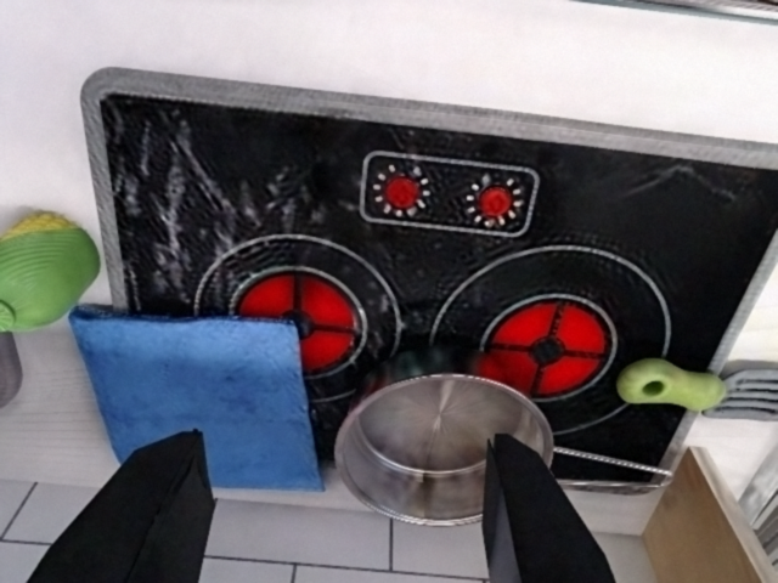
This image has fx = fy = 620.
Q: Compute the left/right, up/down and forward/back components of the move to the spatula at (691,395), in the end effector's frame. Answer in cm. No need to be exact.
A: 14 cm to the right, 7 cm down, 13 cm forward
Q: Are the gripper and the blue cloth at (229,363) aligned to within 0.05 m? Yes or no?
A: No
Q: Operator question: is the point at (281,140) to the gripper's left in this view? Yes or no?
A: Yes
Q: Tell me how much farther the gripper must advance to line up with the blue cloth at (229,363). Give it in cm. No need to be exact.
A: About 14 cm
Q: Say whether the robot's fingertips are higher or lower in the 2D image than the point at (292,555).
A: Higher
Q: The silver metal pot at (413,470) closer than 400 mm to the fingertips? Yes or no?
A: Yes
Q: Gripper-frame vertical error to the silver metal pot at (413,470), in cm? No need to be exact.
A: 13 cm down
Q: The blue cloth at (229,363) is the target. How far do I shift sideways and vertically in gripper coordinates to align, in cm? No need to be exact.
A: 6 cm to the left, 6 cm down
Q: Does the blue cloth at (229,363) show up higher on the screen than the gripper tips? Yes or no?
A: Yes
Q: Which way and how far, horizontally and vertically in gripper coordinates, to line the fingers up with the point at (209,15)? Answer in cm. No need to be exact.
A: 5 cm to the left, 8 cm up
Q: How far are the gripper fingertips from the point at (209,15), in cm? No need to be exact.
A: About 17 cm
